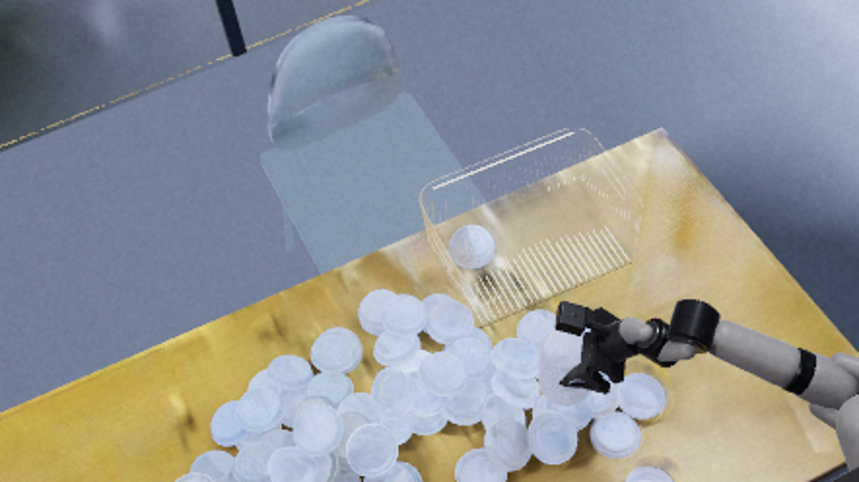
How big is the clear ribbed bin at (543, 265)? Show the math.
Real size ≈ 37.1 cm
Opposite edges: (439, 262), (627, 181)
Size in pixels = sqrt((627 - 439)^2 + (262 - 181)^2) = 205 px
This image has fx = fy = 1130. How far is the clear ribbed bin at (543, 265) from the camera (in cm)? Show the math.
Depth = focal length * real size / size in pixels = 1130 * 37.1 / 205 = 204.5 cm
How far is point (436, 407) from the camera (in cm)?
187.4
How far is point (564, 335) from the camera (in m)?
1.75
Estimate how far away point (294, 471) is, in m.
1.81
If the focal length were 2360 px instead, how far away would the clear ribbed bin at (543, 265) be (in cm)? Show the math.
Depth = focal length * real size / size in pixels = 2360 * 37.1 / 205 = 427.1 cm
